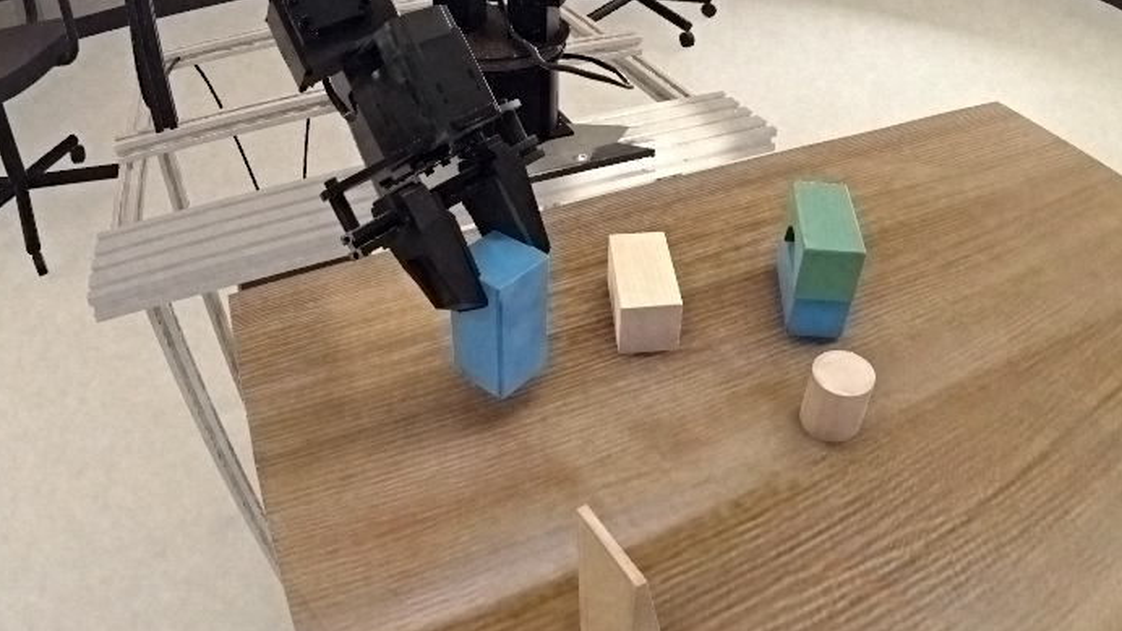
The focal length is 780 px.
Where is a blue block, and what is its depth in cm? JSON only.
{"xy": [483, 343], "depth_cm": 31.2}
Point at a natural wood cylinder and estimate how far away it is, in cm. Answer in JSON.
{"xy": [822, 403], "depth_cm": 32.4}
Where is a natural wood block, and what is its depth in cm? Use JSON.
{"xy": [647, 300], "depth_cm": 36.4}
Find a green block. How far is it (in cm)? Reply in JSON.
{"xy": [832, 270], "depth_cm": 35.7}
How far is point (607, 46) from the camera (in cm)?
73.6
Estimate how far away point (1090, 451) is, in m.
0.326
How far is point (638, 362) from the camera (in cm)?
37.3
